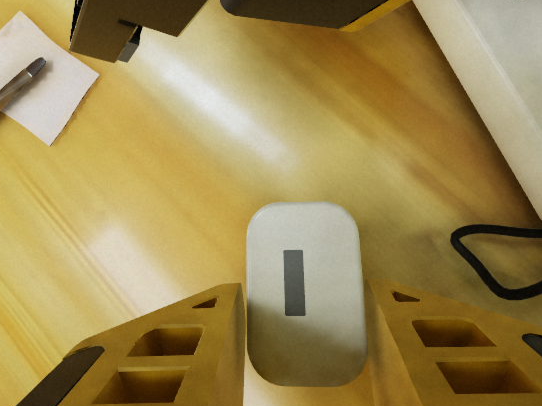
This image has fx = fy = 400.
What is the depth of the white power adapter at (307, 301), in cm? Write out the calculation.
Physical size ≈ 3.7 cm
Edge pixels: (307, 202), (307, 386)
Size in pixels = 386 − 202 = 184 px
Distance = focal length × physical size ÷ size in pixels = 400 × 3.7 ÷ 184 = 8.0 cm
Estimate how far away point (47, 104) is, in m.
0.166
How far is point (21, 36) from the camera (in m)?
0.175
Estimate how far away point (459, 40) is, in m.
0.133
